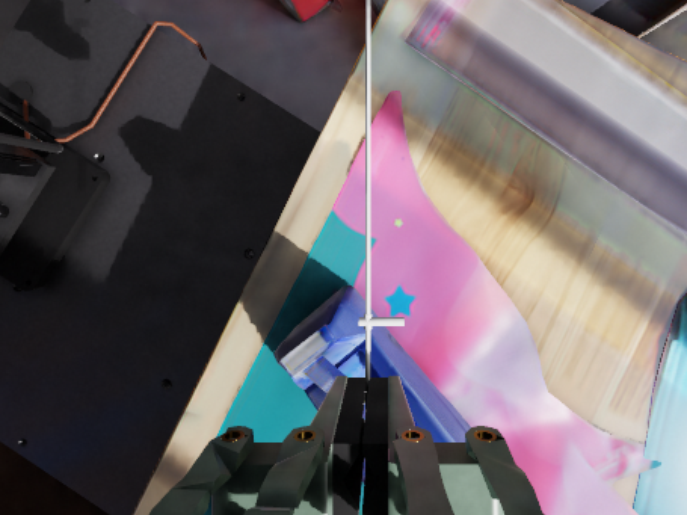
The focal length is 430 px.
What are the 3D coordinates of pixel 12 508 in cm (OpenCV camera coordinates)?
(-53.1, 39.8, 82.3)

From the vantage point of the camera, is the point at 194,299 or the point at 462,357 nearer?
the point at 462,357

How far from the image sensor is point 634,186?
33.3cm

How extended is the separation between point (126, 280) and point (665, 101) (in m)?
0.603

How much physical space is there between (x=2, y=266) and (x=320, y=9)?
691 mm

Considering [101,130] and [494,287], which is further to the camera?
[101,130]

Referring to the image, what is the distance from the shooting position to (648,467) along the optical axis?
0.354m

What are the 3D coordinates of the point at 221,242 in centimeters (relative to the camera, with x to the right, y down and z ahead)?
(-14.2, -2.5, 54.1)

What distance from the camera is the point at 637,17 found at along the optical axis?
2.270 feet

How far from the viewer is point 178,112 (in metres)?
0.532

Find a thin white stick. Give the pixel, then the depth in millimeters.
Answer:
[400,322], 172 millimeters

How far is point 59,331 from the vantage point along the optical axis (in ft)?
1.900

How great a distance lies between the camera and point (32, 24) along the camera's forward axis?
544mm

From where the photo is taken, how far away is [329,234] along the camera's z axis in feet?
1.226

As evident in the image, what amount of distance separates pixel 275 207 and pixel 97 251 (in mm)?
225

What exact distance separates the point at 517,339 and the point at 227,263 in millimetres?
346

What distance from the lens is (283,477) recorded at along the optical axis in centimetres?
10.6

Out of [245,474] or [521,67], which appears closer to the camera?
[245,474]
